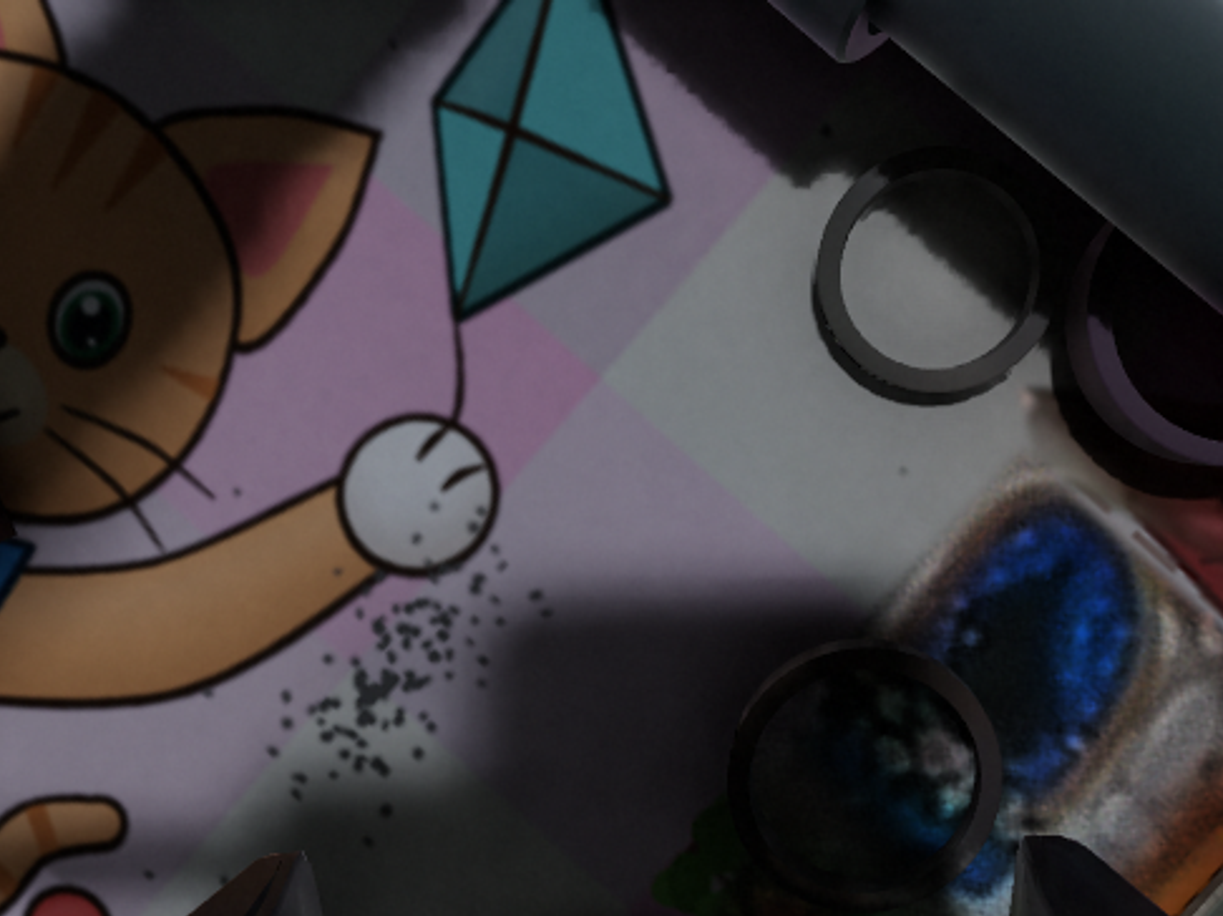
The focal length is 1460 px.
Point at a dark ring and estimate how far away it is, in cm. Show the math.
Position in the image: (917, 876)
Edge pixels: (727, 776), (1001, 776)
Size in the image = 1001 - 727 = 274 px
Physical size ≈ 2.5 cm
Depth = focal length * physical size / size in the image = 1460 * 2.5 / 274 = 13.3 cm
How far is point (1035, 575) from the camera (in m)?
0.137
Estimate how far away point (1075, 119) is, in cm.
10.3
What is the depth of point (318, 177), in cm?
13.8
